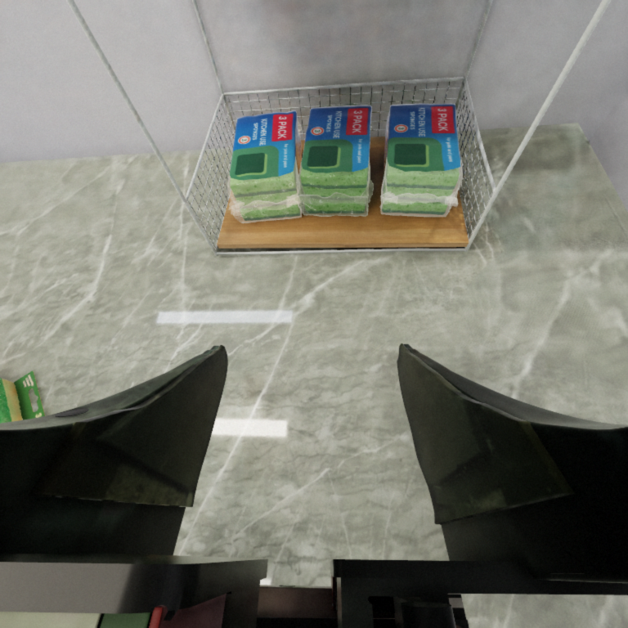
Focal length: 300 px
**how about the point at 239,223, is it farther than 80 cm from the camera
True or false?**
false

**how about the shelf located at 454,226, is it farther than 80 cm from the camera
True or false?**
false

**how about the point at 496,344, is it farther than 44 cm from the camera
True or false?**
false

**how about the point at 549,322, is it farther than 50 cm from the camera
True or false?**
false

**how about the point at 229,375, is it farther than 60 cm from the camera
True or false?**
false

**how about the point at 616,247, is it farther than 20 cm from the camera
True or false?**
true

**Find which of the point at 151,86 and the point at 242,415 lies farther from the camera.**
the point at 151,86

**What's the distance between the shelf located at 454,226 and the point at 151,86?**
43.4 cm

